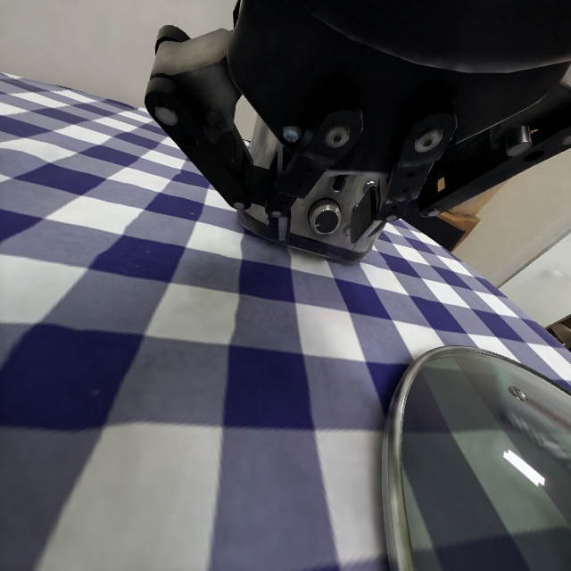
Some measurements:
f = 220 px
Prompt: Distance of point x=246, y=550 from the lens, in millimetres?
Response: The distance from the camera to point x=246, y=550 is 71 millimetres.

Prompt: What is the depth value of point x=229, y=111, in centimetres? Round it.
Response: Point x=229, y=111 sits 7 centimetres from the camera.

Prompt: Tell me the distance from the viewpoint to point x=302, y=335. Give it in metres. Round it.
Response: The z-distance from the camera to point x=302, y=335 is 0.14 metres.

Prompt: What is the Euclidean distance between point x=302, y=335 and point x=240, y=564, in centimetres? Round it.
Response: In the real scene, point x=302, y=335 and point x=240, y=564 are separated by 10 centimetres, point to point.

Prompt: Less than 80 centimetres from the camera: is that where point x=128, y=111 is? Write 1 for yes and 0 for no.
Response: 1

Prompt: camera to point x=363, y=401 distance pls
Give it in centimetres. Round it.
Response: The distance between the lens and point x=363, y=401 is 12 centimetres.

